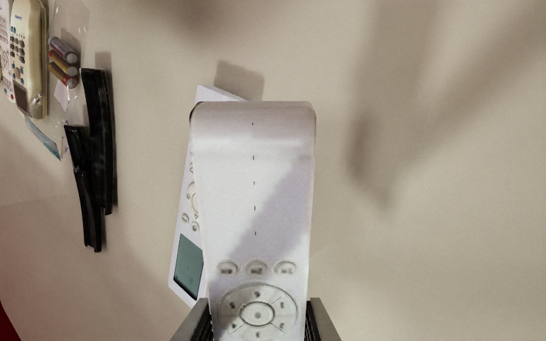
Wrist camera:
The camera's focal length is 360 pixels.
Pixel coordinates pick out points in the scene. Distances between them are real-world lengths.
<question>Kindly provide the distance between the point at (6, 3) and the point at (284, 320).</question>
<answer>I'd say 56.5 centimeters.</answer>
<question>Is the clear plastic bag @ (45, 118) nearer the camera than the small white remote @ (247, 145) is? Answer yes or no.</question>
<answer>no</answer>
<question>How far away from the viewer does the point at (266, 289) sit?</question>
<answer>I'd say 14.2 centimeters.</answer>
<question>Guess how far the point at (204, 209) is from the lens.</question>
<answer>12.6 centimeters, roughly.</answer>
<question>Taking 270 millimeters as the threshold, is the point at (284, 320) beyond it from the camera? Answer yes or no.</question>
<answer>no</answer>
